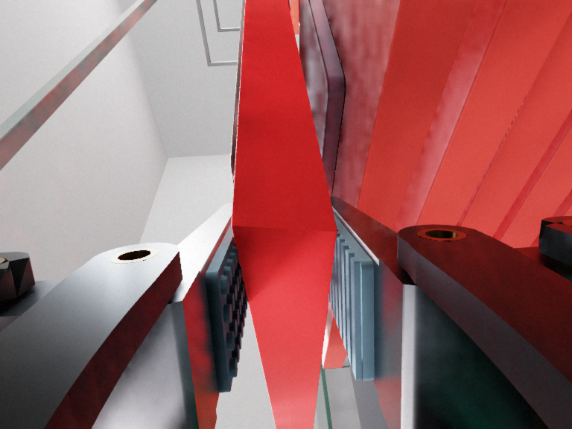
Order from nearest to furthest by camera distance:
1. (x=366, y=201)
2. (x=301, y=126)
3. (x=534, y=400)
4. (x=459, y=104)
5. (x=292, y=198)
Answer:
(x=534, y=400)
(x=292, y=198)
(x=301, y=126)
(x=459, y=104)
(x=366, y=201)

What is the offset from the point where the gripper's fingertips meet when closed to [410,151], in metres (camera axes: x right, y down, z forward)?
(0.053, -0.034, 0.032)

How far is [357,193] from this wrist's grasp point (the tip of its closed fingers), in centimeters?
6.9

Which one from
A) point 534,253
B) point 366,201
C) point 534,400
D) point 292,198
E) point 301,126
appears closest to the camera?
point 534,400

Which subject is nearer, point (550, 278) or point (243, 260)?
point (550, 278)

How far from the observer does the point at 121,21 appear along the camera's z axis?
3.754 feet

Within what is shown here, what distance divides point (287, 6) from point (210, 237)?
0.15 metres

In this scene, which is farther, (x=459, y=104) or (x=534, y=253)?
(x=459, y=104)

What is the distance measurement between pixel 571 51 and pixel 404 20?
0.08m

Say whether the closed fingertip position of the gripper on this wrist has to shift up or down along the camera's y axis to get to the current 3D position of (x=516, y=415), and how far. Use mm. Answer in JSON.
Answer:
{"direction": "down", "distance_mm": 19}

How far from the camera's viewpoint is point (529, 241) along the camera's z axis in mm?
221

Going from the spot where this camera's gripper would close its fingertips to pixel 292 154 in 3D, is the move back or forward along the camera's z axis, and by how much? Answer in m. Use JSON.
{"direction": "back", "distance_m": 0.026}

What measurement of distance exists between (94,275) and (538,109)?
0.18 m

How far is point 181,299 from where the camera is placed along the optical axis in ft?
0.14

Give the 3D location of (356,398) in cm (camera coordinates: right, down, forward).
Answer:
(26.2, 68.4, 129.8)

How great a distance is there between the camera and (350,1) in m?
0.16

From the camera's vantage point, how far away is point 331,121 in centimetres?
19.4

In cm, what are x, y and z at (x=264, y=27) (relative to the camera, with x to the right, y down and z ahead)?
(-0.9, -7.9, 14.7)

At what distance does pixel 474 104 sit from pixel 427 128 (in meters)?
0.02

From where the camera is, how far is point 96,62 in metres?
0.96

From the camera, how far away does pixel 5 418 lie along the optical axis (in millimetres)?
18

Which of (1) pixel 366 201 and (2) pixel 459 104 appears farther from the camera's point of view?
(1) pixel 366 201

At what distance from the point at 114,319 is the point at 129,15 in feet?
4.83

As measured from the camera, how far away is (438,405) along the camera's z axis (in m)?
0.04

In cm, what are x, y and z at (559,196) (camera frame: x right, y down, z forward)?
(15.2, -1.0, 19.3)

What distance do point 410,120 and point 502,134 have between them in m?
0.04

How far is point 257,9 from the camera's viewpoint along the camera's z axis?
0.16 meters
